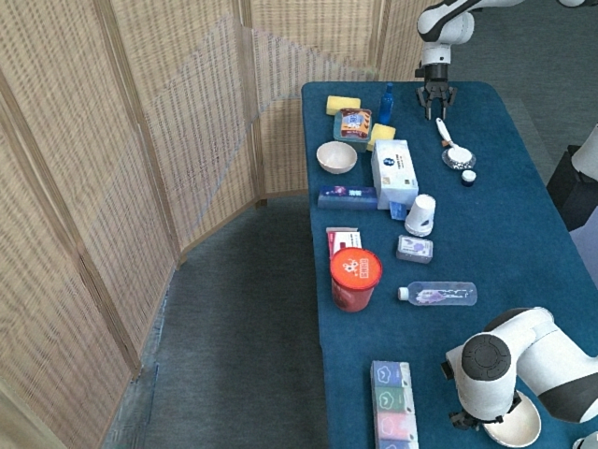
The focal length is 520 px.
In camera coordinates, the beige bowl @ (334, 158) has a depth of 5.2 ft.
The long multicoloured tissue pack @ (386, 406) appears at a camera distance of 3.5 ft.
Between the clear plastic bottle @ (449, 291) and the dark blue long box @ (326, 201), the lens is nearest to the clear plastic bottle.
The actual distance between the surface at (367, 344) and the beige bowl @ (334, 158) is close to 2.0 ft.
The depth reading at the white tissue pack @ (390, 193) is 4.6 ft.
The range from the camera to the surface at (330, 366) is 3.8 ft.
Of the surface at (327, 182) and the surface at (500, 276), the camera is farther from the surface at (327, 182).
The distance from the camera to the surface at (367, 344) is 3.9 ft.
